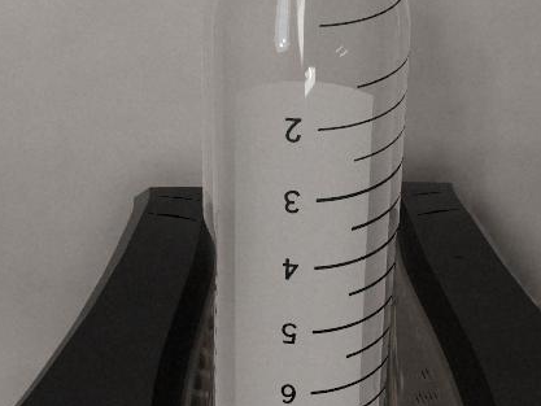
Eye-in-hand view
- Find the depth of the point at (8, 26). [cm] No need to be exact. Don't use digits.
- fourteen centimetres
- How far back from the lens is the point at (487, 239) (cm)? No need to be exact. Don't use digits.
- twelve centimetres
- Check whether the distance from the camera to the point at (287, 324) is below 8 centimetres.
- no
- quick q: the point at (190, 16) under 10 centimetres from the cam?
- no
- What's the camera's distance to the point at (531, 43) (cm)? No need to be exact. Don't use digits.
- fourteen centimetres
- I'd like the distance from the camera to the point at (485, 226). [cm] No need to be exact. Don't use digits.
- fifteen centimetres
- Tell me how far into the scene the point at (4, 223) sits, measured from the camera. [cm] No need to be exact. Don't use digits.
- fifteen centimetres
